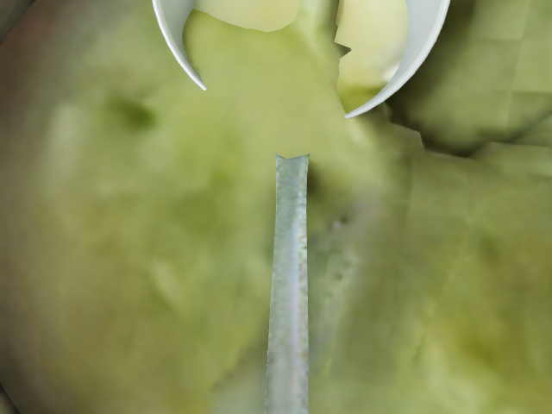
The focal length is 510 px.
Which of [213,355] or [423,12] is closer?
[213,355]

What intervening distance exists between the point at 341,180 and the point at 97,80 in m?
0.080

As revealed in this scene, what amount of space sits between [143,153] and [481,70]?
0.389 ft

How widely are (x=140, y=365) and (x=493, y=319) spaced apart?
9.8cm

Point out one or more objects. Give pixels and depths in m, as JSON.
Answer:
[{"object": "silver steel ladle", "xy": [292, 334], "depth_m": 0.113}]

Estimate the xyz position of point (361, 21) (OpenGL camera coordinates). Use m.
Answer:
(0.027, 0.058, -0.159)

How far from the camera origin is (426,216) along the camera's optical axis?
146 mm

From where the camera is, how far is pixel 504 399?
0.136m

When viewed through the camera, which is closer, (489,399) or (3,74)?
(489,399)

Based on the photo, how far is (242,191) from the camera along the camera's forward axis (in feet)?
0.471

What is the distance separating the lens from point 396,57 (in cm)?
15.6

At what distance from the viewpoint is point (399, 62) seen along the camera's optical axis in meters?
0.156

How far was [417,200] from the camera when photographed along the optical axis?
14.7cm

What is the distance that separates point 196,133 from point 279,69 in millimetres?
31

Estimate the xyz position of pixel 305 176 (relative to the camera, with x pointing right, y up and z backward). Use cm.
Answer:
(0.8, 0.9, -14.1)

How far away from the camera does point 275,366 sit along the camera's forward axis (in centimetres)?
10.9

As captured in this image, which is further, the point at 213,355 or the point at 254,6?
the point at 254,6

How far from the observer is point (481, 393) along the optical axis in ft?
0.449
